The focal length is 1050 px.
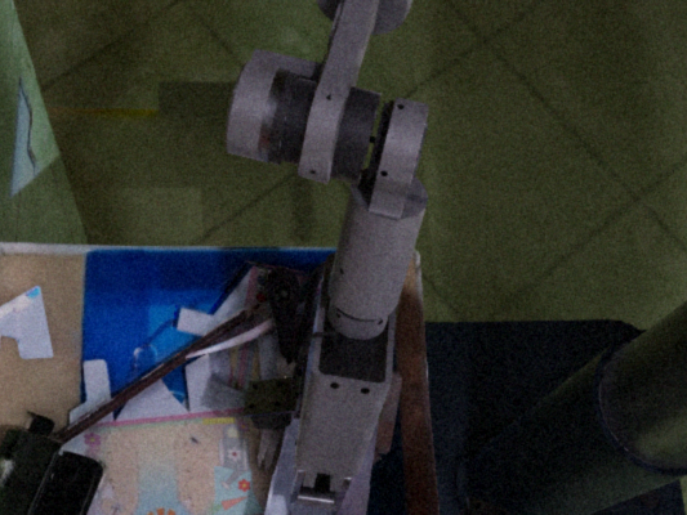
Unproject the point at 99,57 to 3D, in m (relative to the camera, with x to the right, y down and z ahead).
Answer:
(-0.480, -0.395, 2.058)

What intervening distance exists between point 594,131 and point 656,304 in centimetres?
37.8

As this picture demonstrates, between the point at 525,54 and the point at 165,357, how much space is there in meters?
1.564

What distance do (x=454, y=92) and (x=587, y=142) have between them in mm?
287

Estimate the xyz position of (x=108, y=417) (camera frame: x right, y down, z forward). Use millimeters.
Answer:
(-170, 116, 759)

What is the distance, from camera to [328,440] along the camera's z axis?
605 millimetres

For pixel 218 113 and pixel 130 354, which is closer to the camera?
pixel 130 354

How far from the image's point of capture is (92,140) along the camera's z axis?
1991mm

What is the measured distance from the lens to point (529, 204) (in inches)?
80.97

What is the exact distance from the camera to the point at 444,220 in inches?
79.55

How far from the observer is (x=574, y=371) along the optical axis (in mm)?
1679

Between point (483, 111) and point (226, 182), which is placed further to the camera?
point (483, 111)

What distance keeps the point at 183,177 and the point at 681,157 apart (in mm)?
1004

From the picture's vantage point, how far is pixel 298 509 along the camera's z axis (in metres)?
0.733

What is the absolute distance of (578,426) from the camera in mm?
1115

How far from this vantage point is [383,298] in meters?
0.561

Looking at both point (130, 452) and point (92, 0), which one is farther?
point (92, 0)
